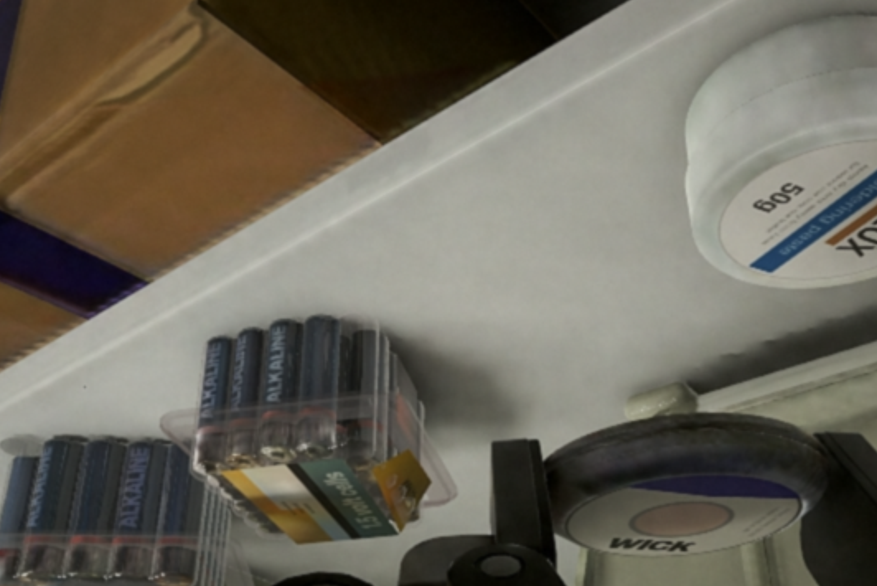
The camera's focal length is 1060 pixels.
What's the z-distance of the small battery pack at x=266, y=438 from the camera?
(A) 0.458 m
(B) 0.284 m
(C) 1.192 m
(D) 0.739 m
=> (B)
What would you say the width of the small battery pack at x=266, y=438 is?
(A) 0.073 m
(B) 0.120 m
=> (A)
depth of the small round disc at x=734, y=496
(A) 0.146 m
(B) 0.083 m
=> (A)
